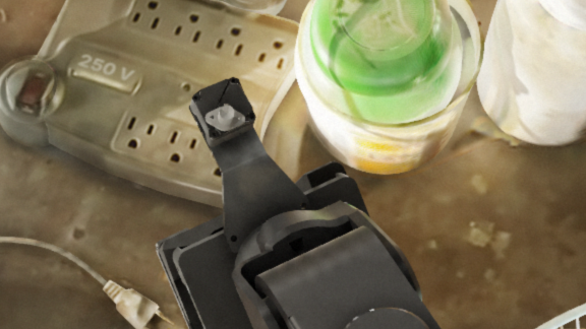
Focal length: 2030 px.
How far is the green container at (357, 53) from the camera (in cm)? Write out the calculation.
Actual size ≈ 9.9 cm
Endpoints: (297, 79), (451, 13)
Size in the image = sqrt((451 - 297)^2 + (79 - 13)^2) = 168 px
Distance from the camera = focal length * actual size / size in the image = 2030 * 9.9 / 168 = 119.6 cm
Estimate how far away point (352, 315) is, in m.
0.929
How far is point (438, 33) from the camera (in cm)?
113.5
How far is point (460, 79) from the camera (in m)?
1.192
